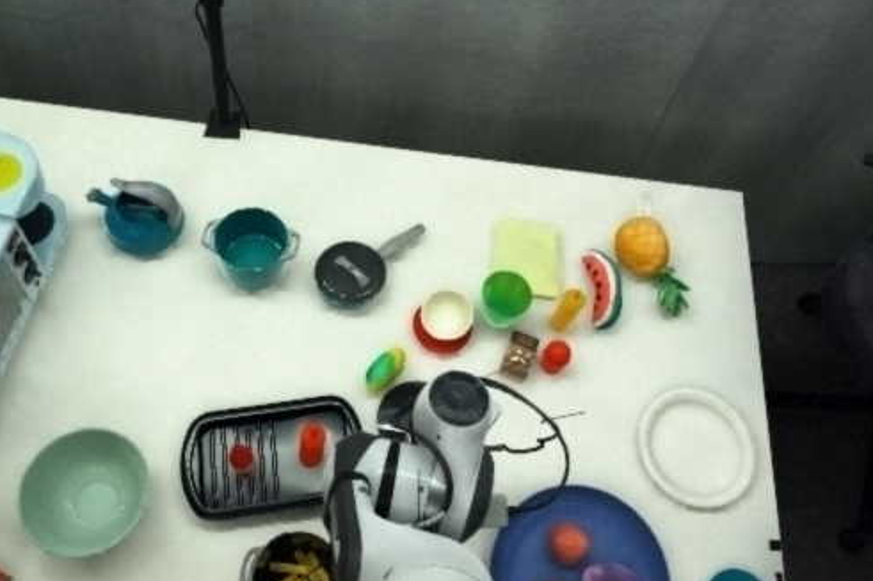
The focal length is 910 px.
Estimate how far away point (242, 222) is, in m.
1.470
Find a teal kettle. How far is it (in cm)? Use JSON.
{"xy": [139, 217], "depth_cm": 149.9}
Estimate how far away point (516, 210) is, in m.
1.581
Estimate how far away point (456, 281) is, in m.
1.498
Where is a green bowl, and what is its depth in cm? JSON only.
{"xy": [75, 475], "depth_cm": 126.4}
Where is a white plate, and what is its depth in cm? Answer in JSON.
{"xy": [694, 421], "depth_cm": 141.1}
